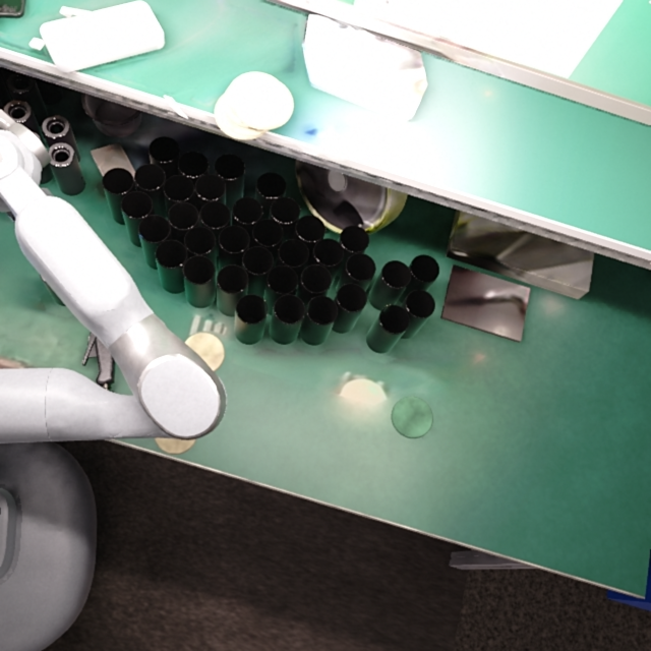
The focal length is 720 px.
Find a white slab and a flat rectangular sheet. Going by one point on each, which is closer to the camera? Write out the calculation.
White slab: at (140, 27), depth ≈ 98.5 cm
Flat rectangular sheet: at (482, 300), depth ≈ 137.9 cm
Depths: 98.5 < 137.9
Closer: white slab
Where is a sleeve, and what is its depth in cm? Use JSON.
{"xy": [314, 318], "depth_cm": 132.8}
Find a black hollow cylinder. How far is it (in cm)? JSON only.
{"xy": [117, 190], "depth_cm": 131.2}
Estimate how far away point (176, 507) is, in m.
2.067
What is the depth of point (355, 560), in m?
2.087
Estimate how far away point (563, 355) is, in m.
1.379
